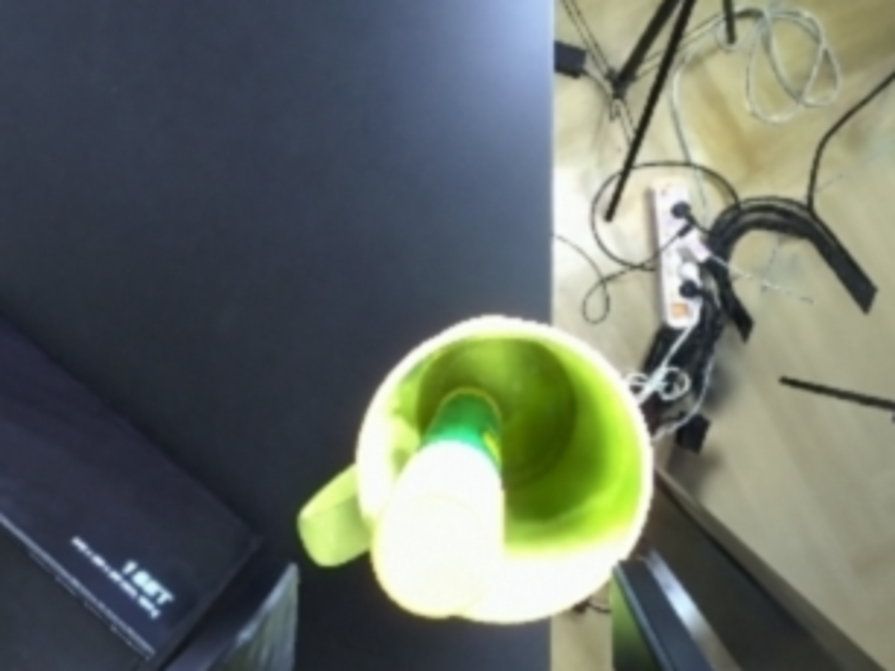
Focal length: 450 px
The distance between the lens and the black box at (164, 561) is 17 cm.
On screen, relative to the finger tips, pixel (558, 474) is higher.
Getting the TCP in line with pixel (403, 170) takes 3 cm left and 13 cm up.
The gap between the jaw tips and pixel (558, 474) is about 11 cm.
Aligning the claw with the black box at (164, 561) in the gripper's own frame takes 12 cm left and 4 cm down.
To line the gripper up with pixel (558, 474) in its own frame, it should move 4 cm right and 1 cm down.
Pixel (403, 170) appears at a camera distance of 23 cm.
